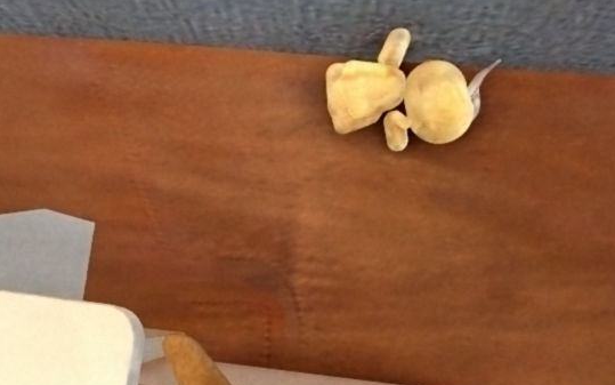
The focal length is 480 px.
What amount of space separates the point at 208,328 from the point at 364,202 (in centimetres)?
9.2

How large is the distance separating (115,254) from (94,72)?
9.4 centimetres

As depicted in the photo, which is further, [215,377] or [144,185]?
[144,185]

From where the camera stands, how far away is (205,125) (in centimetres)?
23.5

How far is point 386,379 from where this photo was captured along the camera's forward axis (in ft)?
0.690

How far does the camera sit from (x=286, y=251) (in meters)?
0.222

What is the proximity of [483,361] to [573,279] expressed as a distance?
57 mm

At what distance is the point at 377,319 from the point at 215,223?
85 millimetres

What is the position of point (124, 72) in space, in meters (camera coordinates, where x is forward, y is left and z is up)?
(0.239, 0.093, 0.061)

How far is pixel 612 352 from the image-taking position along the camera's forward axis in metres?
0.220

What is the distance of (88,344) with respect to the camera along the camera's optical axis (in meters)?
0.110

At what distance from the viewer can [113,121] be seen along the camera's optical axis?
0.761ft

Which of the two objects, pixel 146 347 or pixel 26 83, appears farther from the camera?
pixel 26 83

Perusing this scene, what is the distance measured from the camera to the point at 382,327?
0.709 feet

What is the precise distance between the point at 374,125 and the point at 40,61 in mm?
173

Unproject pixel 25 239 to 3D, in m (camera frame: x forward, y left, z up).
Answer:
(0.214, 0.131, -0.022)

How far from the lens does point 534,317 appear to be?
0.727 feet

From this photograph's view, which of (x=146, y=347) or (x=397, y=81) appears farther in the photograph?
(x=397, y=81)

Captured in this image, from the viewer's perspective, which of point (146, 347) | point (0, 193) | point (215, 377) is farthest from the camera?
point (0, 193)

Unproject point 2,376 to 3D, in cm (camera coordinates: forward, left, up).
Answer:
(10.7, 7.1, -4.3)

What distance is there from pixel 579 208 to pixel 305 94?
0.140m

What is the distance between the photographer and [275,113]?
239mm

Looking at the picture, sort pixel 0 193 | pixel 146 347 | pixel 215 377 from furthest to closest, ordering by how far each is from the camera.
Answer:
pixel 0 193, pixel 146 347, pixel 215 377
